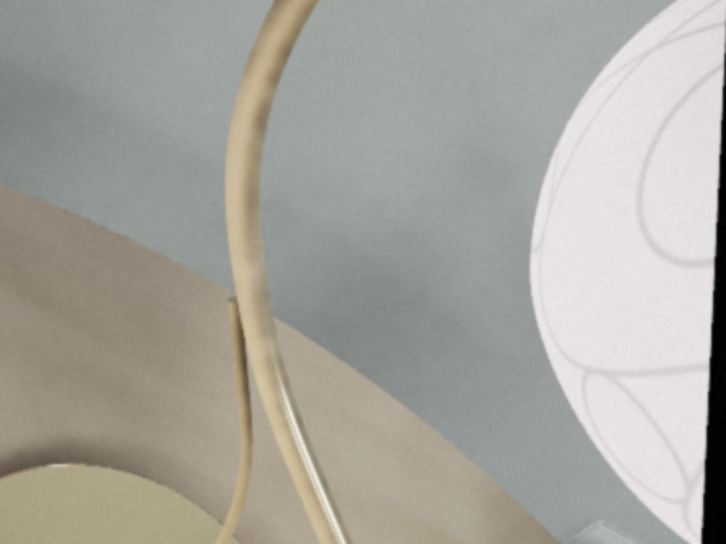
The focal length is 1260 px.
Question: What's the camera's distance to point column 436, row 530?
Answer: About 0.593 meters

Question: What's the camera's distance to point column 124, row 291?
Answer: About 0.570 meters

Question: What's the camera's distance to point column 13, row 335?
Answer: About 0.519 meters

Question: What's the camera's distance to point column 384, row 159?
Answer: About 0.935 meters

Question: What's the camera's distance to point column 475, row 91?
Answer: About 0.887 meters

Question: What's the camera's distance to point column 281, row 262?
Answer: About 1.013 meters

